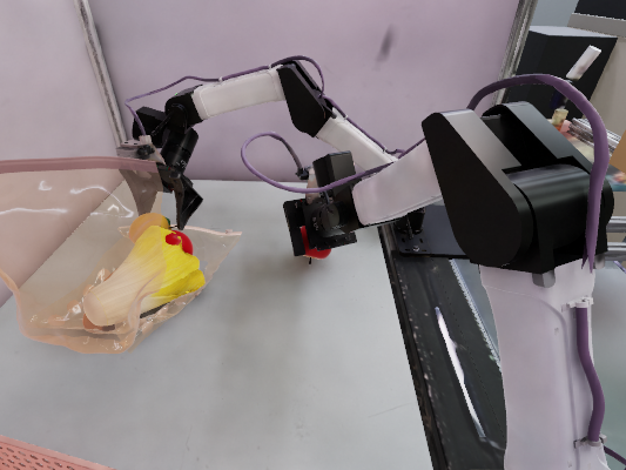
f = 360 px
Input: The translucent plastic bag located at (21, 221): more than 200 mm from the lens or not? (Y/N)
Output: Y
Input: If I'm looking through this camera, how far away is the spot at pixel (341, 370)?
Output: 554 mm
Input: I'd like the distance from the camera to the spot at pixel (150, 122).
Output: 734 mm
Input: Is it the case that the spot at pixel (98, 64) is closer to the camera than the spot at pixel (264, 269)? (Y/N)
Output: N
